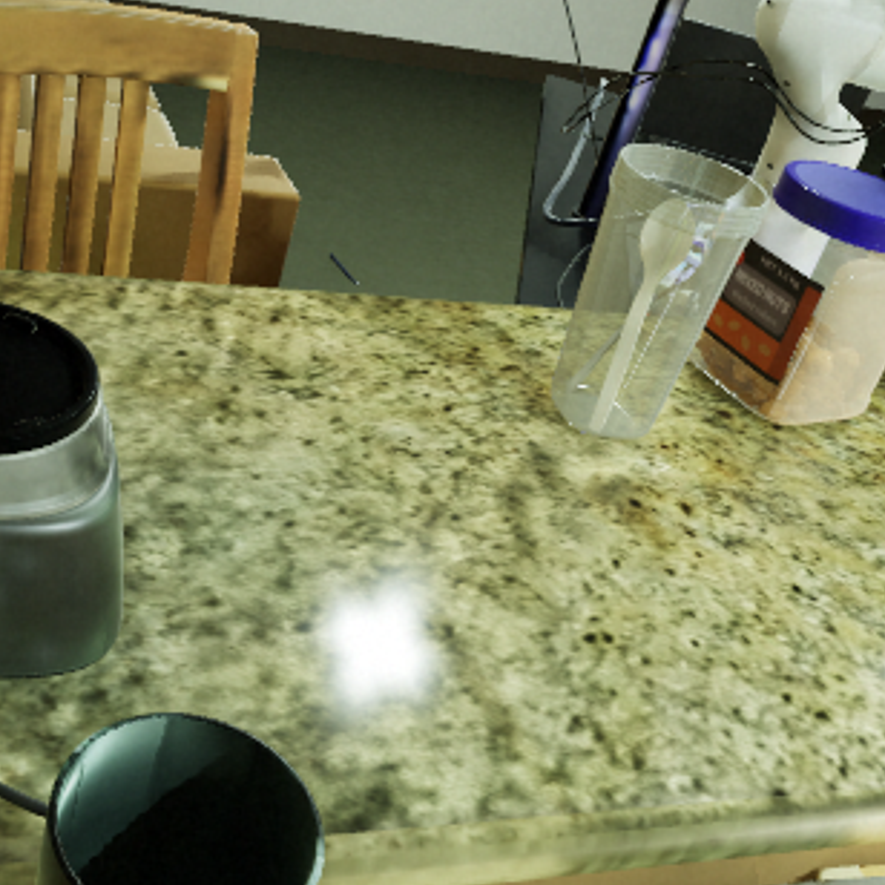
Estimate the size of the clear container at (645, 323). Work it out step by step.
Physical size: about 20.2 cm
Edge pixels: (607, 436), (701, 155)
Size in the image = sqrt((701 - 607)^2 + (436 - 155)^2) = 296 px
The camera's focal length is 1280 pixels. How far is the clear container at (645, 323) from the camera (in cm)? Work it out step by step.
Depth = focal length * physical size / size in the image = 1280 * 20.2 / 296 = 87.4 cm
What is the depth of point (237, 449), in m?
0.780
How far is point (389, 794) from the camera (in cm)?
57.2
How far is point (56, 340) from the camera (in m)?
0.624
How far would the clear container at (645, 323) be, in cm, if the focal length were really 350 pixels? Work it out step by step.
Depth = focal length * physical size / size in the image = 350 * 20.2 / 296 = 23.9 cm
